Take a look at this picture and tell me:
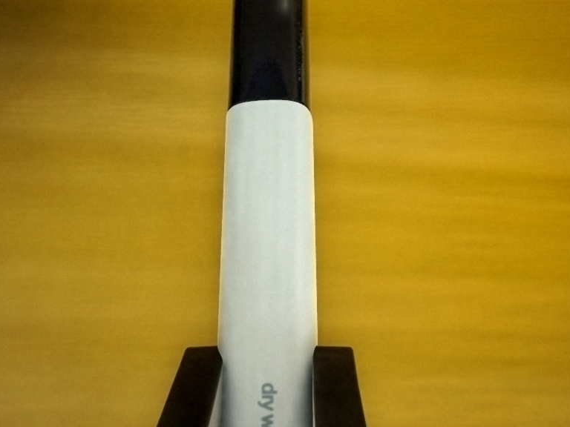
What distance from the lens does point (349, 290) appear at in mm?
133

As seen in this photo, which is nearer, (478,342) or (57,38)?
(478,342)

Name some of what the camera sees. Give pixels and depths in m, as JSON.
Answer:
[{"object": "white marker", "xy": [263, 181], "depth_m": 0.091}]

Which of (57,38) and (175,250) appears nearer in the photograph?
(175,250)

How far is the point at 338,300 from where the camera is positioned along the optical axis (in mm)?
132

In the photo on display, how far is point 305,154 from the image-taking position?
95 mm

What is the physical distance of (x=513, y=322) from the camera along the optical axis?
0.435ft

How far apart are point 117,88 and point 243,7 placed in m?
0.06

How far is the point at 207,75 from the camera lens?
0.509ft

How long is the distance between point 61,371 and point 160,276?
32mm

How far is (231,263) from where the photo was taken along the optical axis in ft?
0.28

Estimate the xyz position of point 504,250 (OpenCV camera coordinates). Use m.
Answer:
(0.063, 0.011, 0.140)

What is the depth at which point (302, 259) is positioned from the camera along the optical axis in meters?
0.09

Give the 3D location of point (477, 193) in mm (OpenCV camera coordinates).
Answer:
(57, -6, 146)

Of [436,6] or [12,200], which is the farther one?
[436,6]

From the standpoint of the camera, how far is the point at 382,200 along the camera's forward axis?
0.14 m
